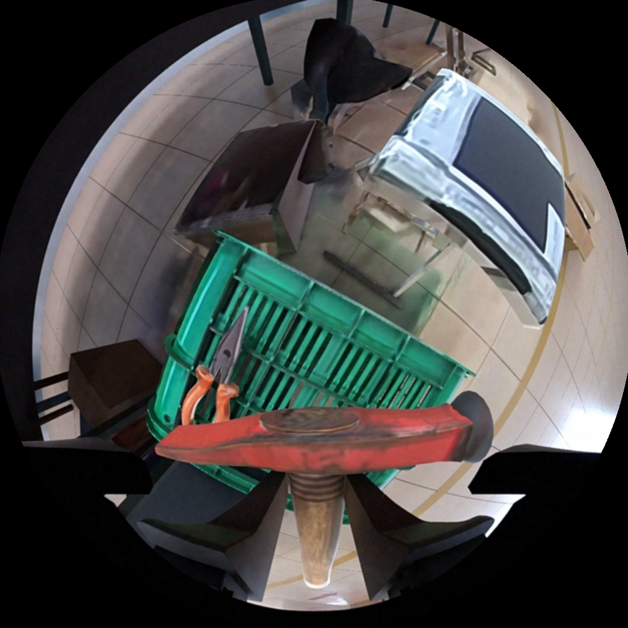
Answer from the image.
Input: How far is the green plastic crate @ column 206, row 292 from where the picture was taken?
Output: 8.6 inches.
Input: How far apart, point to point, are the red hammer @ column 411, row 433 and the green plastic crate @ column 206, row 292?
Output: 8.8 inches.
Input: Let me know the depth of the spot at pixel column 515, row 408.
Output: 32.8 inches.
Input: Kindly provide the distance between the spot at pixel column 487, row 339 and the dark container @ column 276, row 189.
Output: 41.7 inches.
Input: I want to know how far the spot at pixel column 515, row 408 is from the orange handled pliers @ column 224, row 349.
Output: 60.4 inches.
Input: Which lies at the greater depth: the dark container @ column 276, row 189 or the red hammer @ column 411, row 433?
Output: The dark container.
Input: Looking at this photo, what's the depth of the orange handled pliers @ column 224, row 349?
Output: 7.6 inches.
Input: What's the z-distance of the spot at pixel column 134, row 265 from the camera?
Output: 32.2 inches.
